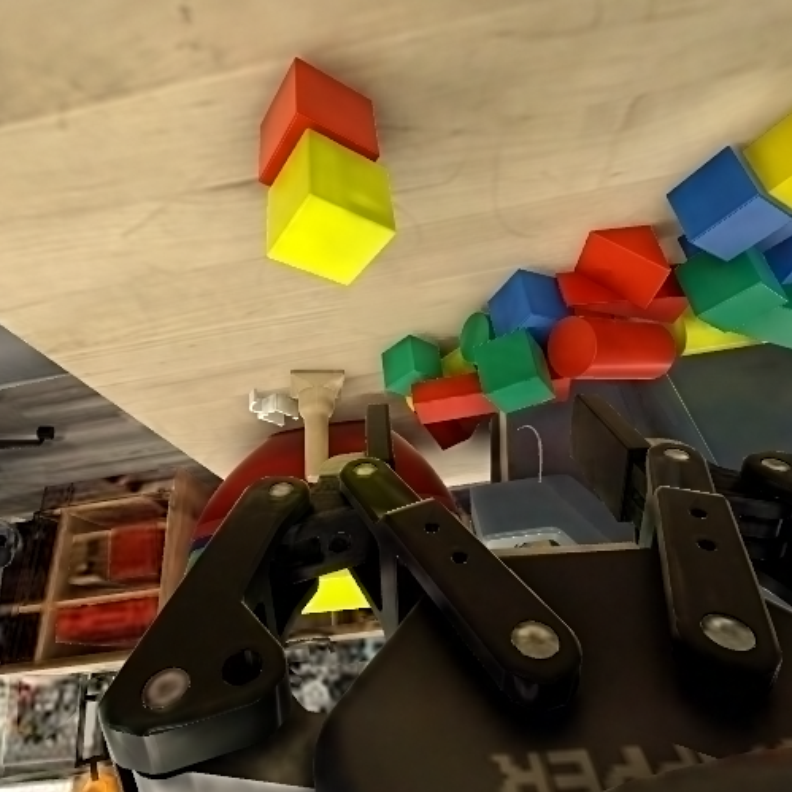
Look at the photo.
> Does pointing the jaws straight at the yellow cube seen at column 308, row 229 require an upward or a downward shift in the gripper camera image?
Up, in the image.
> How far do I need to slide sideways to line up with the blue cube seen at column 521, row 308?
Close to 4.2cm right.
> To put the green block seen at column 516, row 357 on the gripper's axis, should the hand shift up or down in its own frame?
The gripper should go down.
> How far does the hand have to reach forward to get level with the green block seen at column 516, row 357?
The green block seen at column 516, row 357 is 9.3cm ahead.
